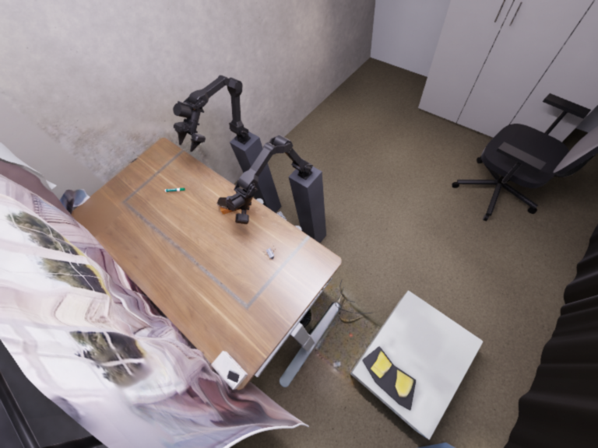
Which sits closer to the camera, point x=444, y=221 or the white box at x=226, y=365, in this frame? The white box at x=226, y=365.
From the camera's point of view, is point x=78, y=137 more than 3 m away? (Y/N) N.
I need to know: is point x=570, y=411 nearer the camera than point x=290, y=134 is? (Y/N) Y.
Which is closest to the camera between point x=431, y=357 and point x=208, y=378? Point x=208, y=378.
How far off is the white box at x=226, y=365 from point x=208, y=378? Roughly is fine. 0.2 m.
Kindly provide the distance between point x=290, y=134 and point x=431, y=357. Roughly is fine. 2.3 m.
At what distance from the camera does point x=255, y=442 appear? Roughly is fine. 1.8 m.
